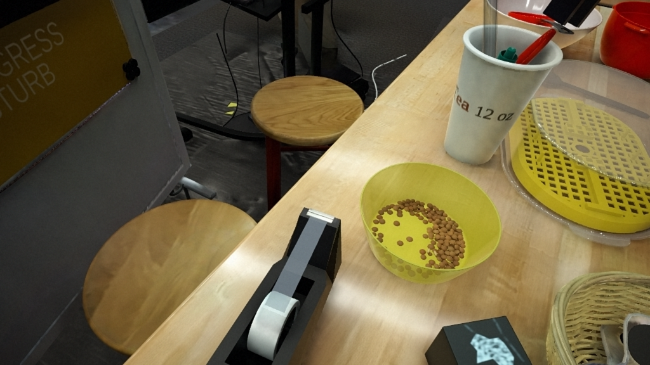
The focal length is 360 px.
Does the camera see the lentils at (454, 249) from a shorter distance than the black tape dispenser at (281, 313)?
No.
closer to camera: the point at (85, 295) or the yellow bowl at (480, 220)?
The yellow bowl at (480, 220).
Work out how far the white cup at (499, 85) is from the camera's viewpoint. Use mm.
About 339 mm.
